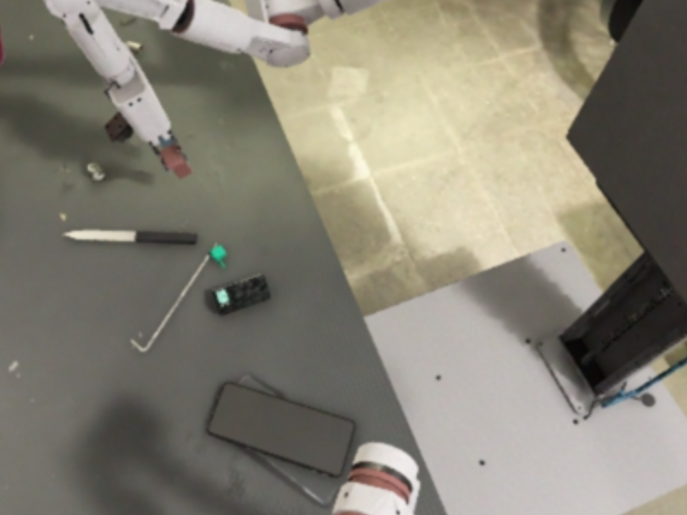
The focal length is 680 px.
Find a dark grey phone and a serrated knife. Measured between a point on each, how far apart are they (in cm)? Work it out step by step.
Dark grey phone: pixel (329, 445), depth ≈ 84.8 cm
Serrated knife: pixel (155, 235), depth ≈ 99.0 cm
Difference across the image ≈ 36.0 cm
Depth difference = 99.0 - 84.8 = 14.2 cm
Total distance = sqrt(difference across the image^2 + depth difference^2) = sqrt(36.0^2 + 14.2^2) = 38.7 cm
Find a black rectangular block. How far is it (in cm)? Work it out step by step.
Position in the image: (241, 295)
Opposite edges: (215, 304), (268, 285)
Apparent span = sqrt((268 - 215)^2 + (304 - 285)^2) = 56 px
Physical span ≈ 7.6 cm
Depth = focal length * physical span / apparent span = 680 * 7.6 / 56 = 92.3 cm
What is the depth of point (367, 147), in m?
2.209
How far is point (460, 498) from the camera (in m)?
1.326
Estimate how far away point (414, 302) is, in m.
1.522
